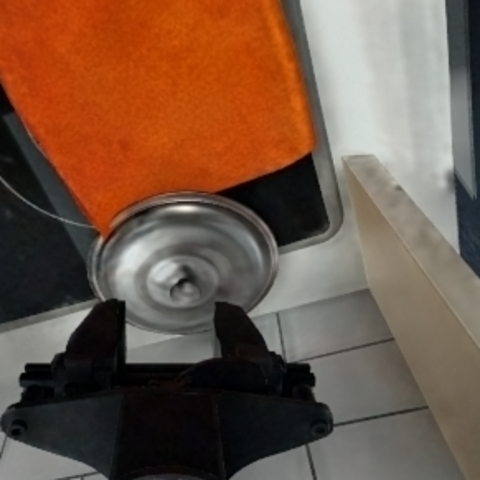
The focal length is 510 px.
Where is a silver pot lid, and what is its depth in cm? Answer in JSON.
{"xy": [238, 251], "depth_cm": 22.8}
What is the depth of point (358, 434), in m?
0.196
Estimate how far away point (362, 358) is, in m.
0.223
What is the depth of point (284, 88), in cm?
18.8
